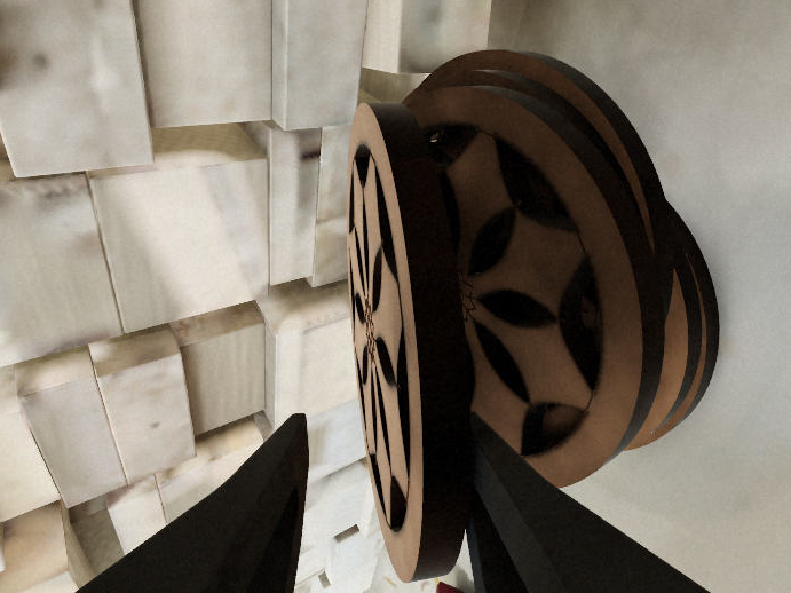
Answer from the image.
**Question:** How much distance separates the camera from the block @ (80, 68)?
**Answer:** 0.154 m

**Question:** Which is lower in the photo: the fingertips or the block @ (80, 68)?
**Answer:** the fingertips

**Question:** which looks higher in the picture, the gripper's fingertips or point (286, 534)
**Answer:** the gripper's fingertips

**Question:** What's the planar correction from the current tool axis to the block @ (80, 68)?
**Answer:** 0.091 m left / 0.075 m up

